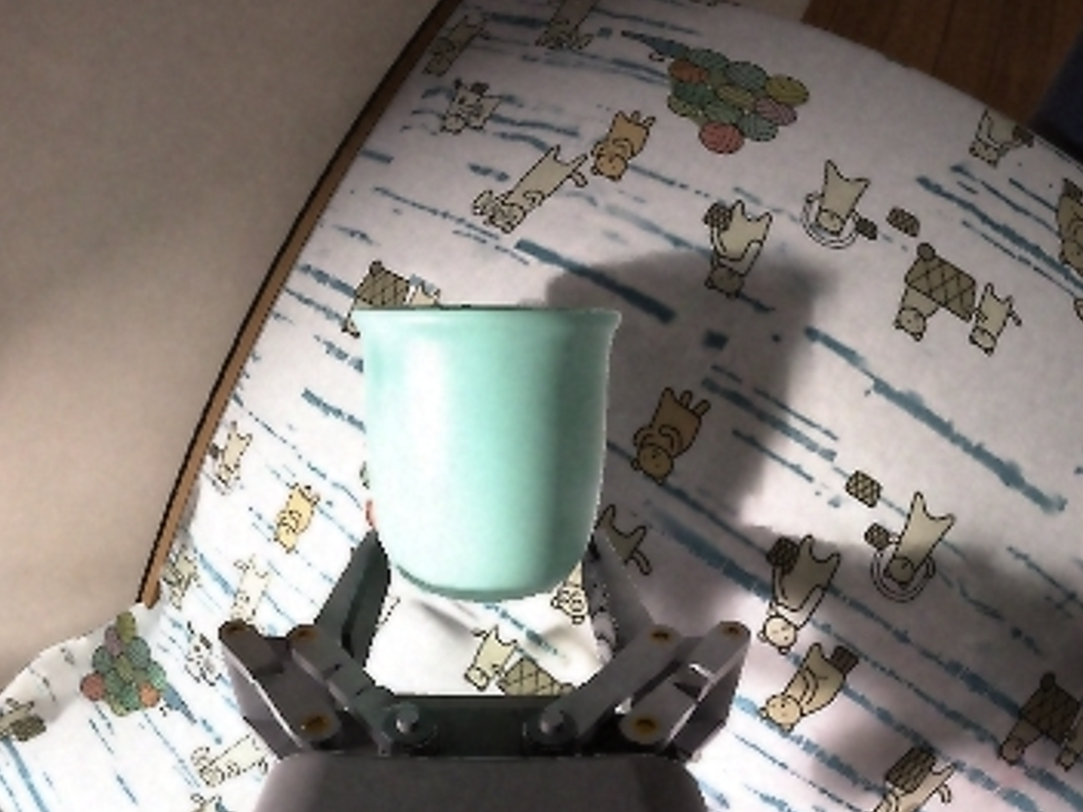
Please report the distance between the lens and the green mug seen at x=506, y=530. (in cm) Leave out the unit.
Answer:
16.4
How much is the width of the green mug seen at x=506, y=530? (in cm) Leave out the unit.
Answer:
7.2
